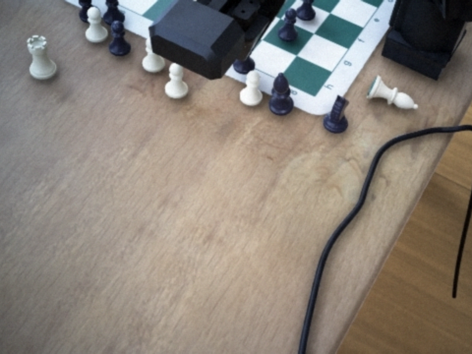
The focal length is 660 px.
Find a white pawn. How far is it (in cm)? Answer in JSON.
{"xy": [93, 34], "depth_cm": 61.9}
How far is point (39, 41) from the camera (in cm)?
57.3
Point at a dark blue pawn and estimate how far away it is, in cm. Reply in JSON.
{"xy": [286, 32], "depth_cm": 64.6}
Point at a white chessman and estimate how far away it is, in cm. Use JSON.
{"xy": [37, 46], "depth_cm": 56.3}
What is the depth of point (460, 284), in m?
1.384
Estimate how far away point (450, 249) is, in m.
1.433
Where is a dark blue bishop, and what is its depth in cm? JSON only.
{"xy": [286, 103], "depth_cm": 59.1}
